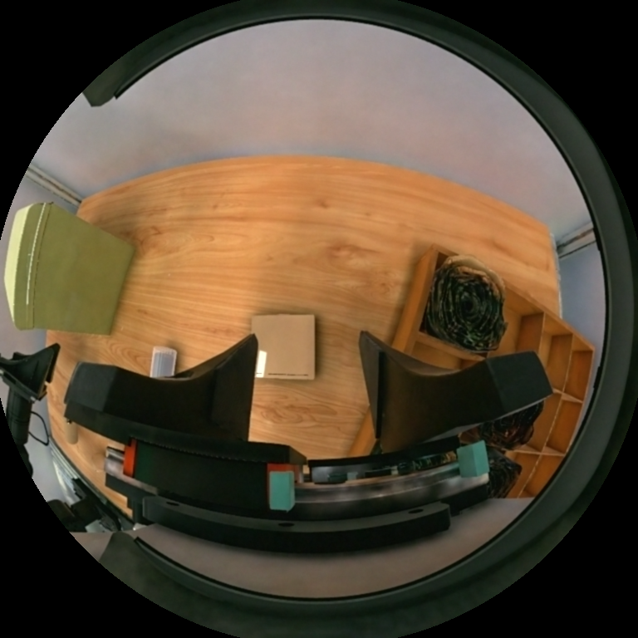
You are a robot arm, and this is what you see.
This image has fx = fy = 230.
The distance between the lens and the beige square case near [287, 353] is 0.226 meters.
The rolled dark green tie near [468, 282] lies at roughly 0.175 meters from the camera.
The real-world distance between the rolled dark green tie near [468, 282] and the beige square case near [287, 353] is approximately 0.189 meters.
Comparing the spot at [195, 177] and the spot at [524, 439], the more distant object is the spot at [195, 177].
Relative to the camera, the green box near [82, 277] sits at a depth of 0.182 meters.
